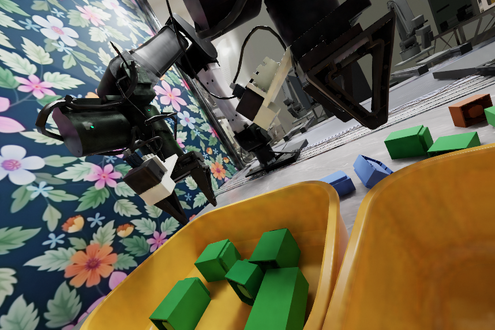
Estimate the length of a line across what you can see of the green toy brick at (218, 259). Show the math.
Physical size ≈ 5.5 cm
Edges: (204, 278), (231, 242)
Apparent size = sqrt((231 - 204)^2 + (278 - 242)^2) = 45 px
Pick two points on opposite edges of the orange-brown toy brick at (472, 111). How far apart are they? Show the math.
Physical size ≈ 3.7 cm
Edges: (467, 98), (477, 123)
Apparent size = sqrt((477 - 467)^2 + (123 - 98)^2) = 27 px
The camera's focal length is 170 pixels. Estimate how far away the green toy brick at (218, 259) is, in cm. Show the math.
Distance from the camera = focal length * physical size / apparent size = 170 * 5.5 / 45 = 20.8 cm
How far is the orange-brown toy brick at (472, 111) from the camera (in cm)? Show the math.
Distance from the camera = focal length * physical size / apparent size = 170 * 3.7 / 27 = 23.3 cm
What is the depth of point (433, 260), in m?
0.114
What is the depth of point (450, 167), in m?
0.105
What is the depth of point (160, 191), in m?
0.210
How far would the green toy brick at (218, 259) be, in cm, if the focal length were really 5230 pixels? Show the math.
Distance from the camera = focal length * physical size / apparent size = 5230 * 5.5 / 45 = 639.2 cm
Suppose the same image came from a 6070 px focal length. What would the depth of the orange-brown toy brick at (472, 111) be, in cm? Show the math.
Distance from the camera = focal length * physical size / apparent size = 6070 * 3.7 / 27 = 831.8 cm
